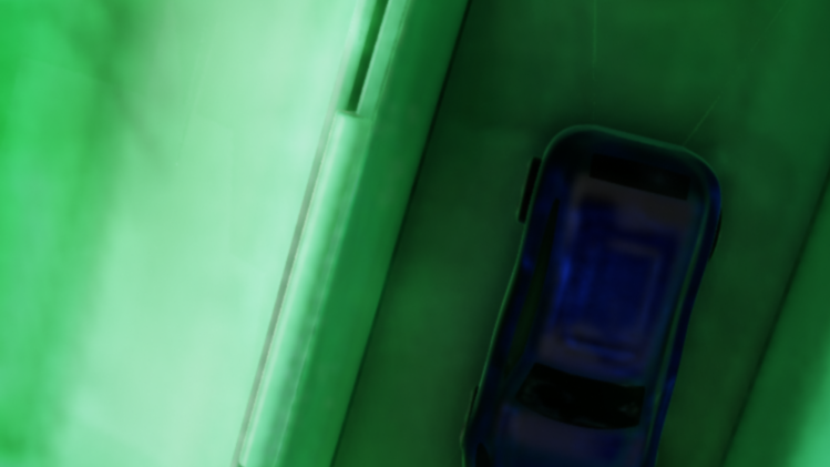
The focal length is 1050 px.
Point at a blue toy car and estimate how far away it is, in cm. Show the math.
Location: (607, 394)
Edge pixels: (502, 305), (683, 351)
Span in pixels = √((683 - 502)² + (351 - 305)²) = 187 px
True span ≈ 3.0 cm
Depth = focal length · true span / span in pixels = 1050 · 3.0 / 187 = 16.8 cm
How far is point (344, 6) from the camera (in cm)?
14.2
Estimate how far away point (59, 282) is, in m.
0.163
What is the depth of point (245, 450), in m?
0.123
